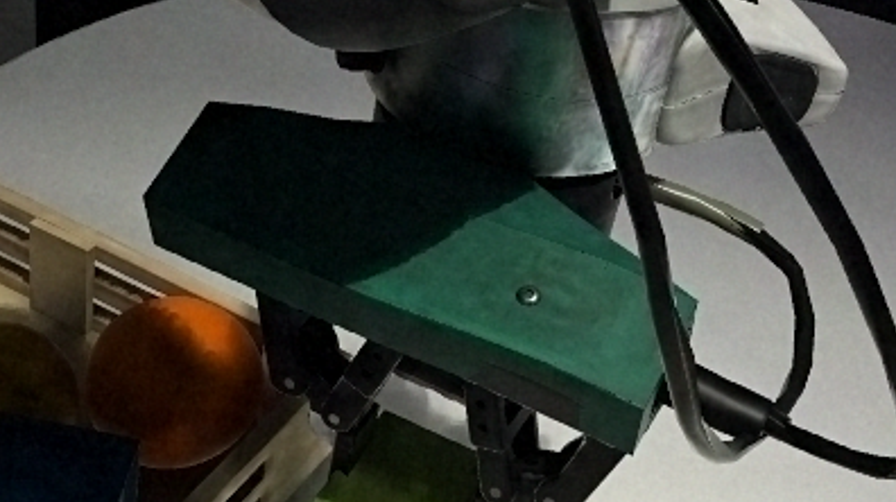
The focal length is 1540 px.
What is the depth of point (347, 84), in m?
0.894
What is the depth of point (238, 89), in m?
0.870
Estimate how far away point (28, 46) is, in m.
1.626
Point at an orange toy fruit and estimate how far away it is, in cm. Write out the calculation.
Position in the image: (141, 385)
Edges: (106, 326), (242, 434)
Size in the image = sqrt((242 - 106)^2 + (434 - 326)^2) = 174 px
True size: about 6.8 cm
Distance from the camera = focal length * true size / size in the image = 1540 * 6.8 / 174 = 60.2 cm
